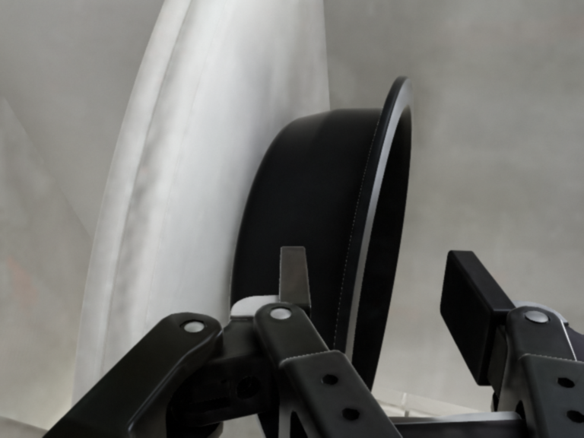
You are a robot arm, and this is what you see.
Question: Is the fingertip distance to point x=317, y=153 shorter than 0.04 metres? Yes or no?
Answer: No.

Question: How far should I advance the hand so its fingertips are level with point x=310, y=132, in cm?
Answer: Looks like 8 centimetres.

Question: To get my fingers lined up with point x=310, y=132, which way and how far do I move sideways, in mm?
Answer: Around 15 millimetres left.

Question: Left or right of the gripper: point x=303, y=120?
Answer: Easy: left.

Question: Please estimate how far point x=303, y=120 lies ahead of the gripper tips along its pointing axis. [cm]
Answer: 10 centimetres or so.

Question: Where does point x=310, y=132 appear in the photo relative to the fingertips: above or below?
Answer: Point x=310, y=132 appears above the fingertips in the photo.

